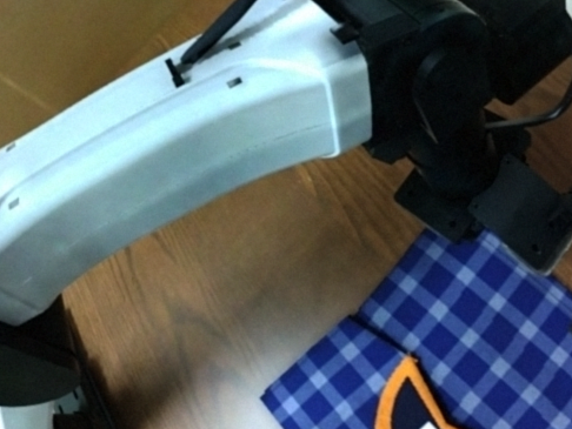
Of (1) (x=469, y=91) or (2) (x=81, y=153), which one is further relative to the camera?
(1) (x=469, y=91)

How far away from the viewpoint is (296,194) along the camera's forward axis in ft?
1.623

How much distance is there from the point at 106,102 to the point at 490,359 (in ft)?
1.190

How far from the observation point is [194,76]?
0.465 ft

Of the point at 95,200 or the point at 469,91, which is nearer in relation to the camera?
the point at 95,200

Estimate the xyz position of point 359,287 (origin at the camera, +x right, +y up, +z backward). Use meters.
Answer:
(0.074, -0.073, -0.425)

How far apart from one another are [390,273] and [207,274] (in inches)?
8.59

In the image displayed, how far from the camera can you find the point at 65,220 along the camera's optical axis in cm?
14.2

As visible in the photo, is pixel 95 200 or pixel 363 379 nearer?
pixel 95 200

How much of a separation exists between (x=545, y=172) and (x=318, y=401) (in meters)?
0.324

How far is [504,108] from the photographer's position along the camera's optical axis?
1.394ft

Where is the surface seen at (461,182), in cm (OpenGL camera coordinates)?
(11.5, 2.1, -26.4)

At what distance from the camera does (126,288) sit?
1.812 feet

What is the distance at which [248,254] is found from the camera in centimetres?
49.2

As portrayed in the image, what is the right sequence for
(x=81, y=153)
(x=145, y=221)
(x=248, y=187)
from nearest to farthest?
1. (x=81, y=153)
2. (x=145, y=221)
3. (x=248, y=187)

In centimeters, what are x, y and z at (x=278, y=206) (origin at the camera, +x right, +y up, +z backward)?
(-0.9, 1.0, -49.9)

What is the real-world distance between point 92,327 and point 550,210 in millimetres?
571

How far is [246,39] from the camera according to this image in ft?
0.484

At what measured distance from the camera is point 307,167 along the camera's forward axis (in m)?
0.501

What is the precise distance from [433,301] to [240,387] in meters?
0.222

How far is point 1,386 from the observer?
17.3cm

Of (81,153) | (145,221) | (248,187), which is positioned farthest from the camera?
(248,187)

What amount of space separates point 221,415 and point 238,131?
0.383 meters
